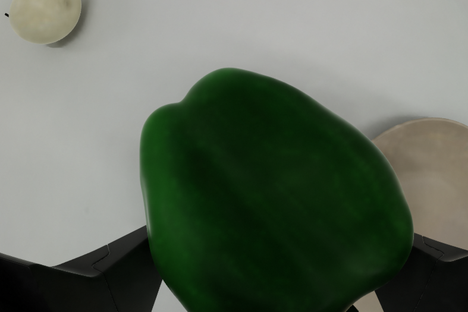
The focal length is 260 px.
How far left/right must the TCP travel to sit in line with the pale yellow pear in millimetres?
left 190

Advance the TCP 130 mm along its approach direction: would it remain short of the pale yellow pear? Yes or no?
no

Please tell me how far I should go up or down in the gripper's frame to center on the pale yellow pear. I need it in millimetres.
up 135

